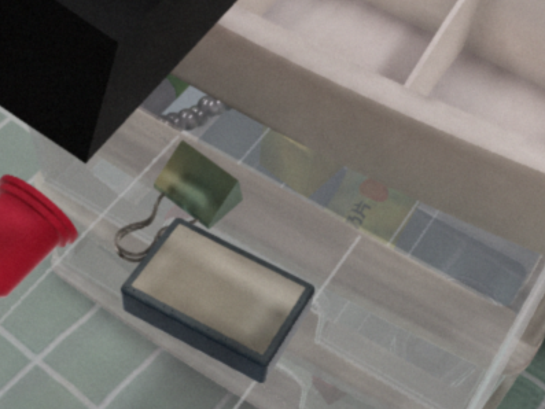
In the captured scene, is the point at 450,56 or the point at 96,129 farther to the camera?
the point at 450,56

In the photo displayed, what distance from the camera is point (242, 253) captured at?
289 mm

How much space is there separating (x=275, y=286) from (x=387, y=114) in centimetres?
7.0

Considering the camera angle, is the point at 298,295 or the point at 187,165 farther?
the point at 187,165

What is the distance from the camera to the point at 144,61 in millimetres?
122

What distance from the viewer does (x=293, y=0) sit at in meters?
0.293

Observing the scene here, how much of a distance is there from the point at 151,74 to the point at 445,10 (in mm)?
172

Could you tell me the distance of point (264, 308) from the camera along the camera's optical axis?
0.278 m

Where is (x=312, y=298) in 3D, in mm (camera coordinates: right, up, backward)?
(13, -30, -286)

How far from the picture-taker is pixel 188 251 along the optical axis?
0.288 m

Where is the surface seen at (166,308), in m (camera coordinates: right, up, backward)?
(-0.032, -0.031, -0.275)

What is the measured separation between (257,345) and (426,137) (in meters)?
0.079

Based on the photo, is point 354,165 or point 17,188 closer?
point 354,165

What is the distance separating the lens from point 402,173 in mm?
253

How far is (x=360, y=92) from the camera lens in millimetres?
244

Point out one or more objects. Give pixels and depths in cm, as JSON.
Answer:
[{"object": "small box", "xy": [251, 328], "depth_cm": 27.3}, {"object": "green binder clip", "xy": [207, 205], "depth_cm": 30.8}]

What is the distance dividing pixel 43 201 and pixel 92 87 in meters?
0.170

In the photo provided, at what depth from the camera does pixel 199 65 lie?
0.268 m
